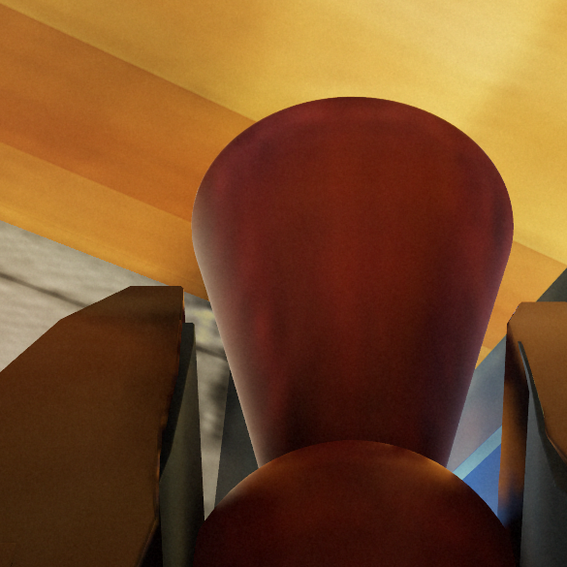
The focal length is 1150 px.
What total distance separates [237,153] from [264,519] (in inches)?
2.00

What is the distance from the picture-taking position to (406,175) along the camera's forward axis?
0.121 m

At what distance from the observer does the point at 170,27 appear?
0.697ft

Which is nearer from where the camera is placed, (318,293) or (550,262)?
(318,293)

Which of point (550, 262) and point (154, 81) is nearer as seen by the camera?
point (154, 81)

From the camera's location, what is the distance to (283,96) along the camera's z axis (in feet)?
0.726

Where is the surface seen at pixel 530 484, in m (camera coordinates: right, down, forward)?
(0.018, 0.015, 0.083)

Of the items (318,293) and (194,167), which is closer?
(318,293)

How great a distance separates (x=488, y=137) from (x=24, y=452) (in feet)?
0.539

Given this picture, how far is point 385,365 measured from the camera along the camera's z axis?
0.108m

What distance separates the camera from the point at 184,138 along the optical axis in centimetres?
22.9

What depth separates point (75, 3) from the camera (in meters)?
0.210

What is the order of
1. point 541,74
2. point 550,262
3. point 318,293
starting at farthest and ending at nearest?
point 550,262, point 541,74, point 318,293

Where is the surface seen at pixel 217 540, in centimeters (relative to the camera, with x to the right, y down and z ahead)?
(-0.5, 2.0, 9.2)

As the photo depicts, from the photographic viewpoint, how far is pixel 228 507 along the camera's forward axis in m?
0.094

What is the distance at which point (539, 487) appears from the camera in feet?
0.260

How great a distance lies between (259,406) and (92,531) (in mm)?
44

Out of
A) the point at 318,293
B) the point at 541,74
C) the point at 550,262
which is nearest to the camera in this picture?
the point at 318,293

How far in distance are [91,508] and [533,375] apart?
0.115ft

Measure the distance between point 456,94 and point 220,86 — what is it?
1.79 inches

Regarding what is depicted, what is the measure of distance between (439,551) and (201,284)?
0.172 metres

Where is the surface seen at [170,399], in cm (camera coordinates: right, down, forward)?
(-0.8, 0.8, 8.5)

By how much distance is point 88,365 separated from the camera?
8.9cm
